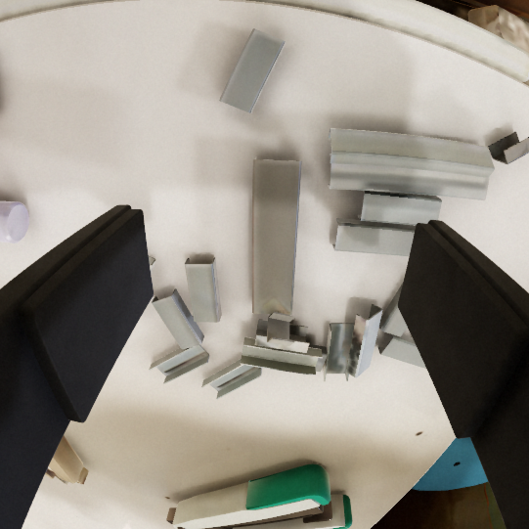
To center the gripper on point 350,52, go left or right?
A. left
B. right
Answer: B.
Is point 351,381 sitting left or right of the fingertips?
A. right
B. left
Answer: A.
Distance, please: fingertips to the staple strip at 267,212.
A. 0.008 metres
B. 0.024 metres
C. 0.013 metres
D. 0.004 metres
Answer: B.
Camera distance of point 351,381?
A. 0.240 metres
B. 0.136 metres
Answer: B.
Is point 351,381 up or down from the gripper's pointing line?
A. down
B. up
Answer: A.
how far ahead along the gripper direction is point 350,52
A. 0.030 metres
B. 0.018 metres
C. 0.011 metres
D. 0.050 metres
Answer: A.
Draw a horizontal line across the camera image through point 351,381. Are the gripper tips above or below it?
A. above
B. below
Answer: A.
